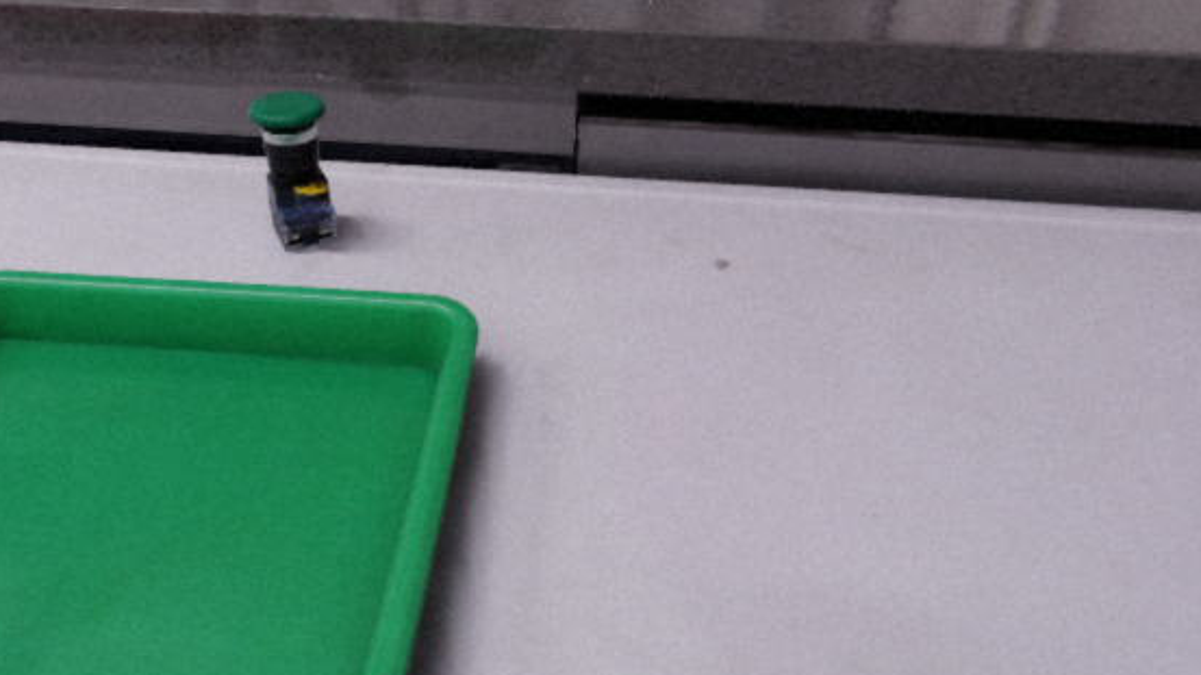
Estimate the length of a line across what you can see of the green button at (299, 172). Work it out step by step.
Actual size: about 8.3 cm
Endpoints: (282, 91), (315, 244)
Apparent size = sqrt((315 - 282)^2 + (244 - 91)^2) = 157 px
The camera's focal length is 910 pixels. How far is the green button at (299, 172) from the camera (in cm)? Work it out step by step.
Depth = focal length * actual size / apparent size = 910 * 8.3 / 157 = 48.1 cm
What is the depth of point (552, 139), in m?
0.564
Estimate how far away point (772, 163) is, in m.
0.554
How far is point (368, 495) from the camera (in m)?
0.335
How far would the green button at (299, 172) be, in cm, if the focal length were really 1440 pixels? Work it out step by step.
Depth = focal length * actual size / apparent size = 1440 * 8.3 / 157 = 76.1 cm
